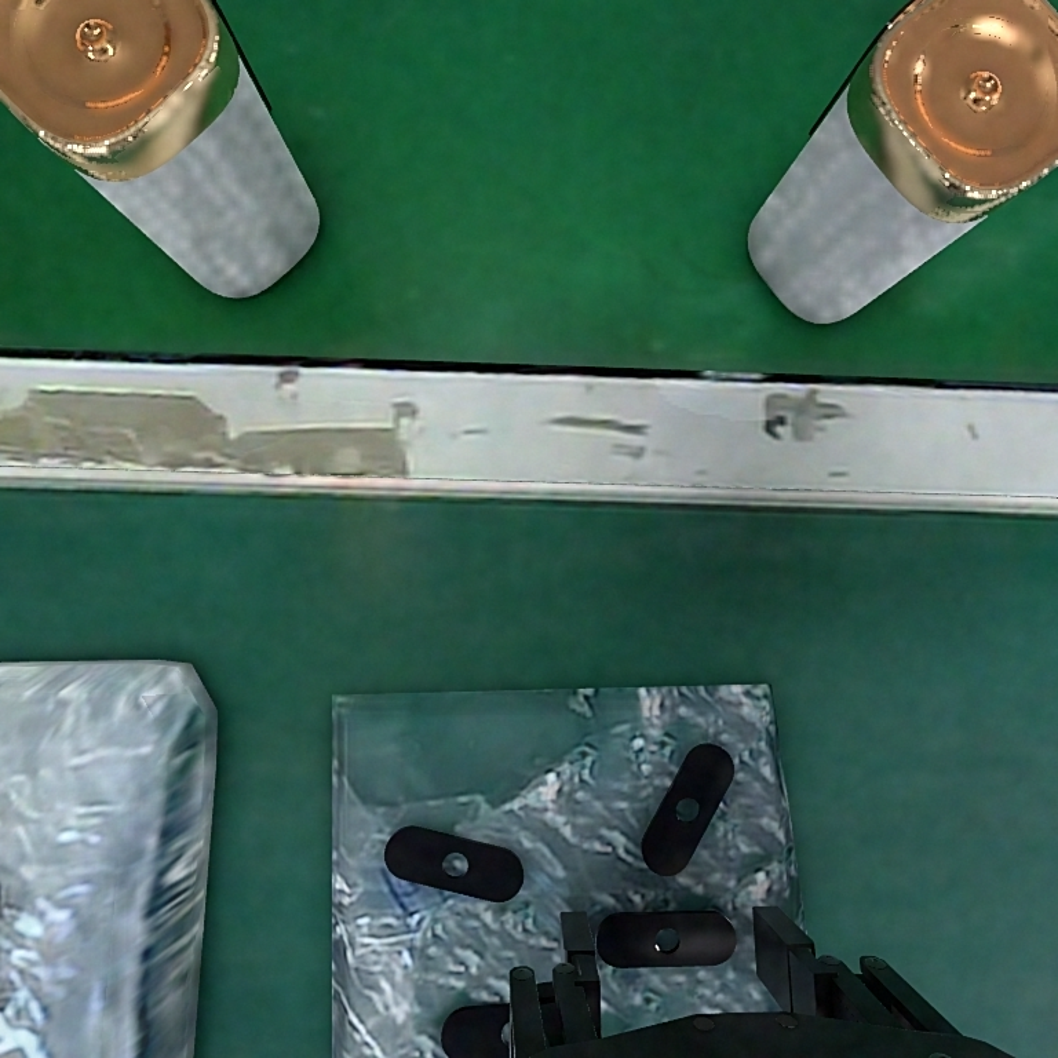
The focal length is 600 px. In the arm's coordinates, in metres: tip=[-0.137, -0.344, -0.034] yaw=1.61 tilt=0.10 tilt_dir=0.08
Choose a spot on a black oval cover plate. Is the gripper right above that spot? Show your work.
Black oval cover plate: pixel (412, 843)
Going straight down, the gripper lands at: (656, 907)
Offset right in the picture ≈ -0.074 m
Offset up in the picture ≈ 0.022 m
Picture right, in the arm's axes = (cos(yaw), sin(yaw)) = (cos(1.61), sin(1.61)) = (-0.039, 0.999)
Picture up, in the arm's axes = (-sin(yaw), cos(yaw)) = (-0.999, -0.039)
Move = offset right · picture right + offset up · picture up = -0.074 · (-0.039, 0.999) + 0.022 · (-0.999, -0.039) = (-0.019, -0.075) m
Target = tip + move = (-0.137, -0.344) + (-0.019, -0.075) = (-0.156, -0.419) m
Distance to move = √((-0.019)² + (-0.075)²) = 0.077 m
Lined up (within 0.02 m)? 0.077 ≥ 0.02, so no
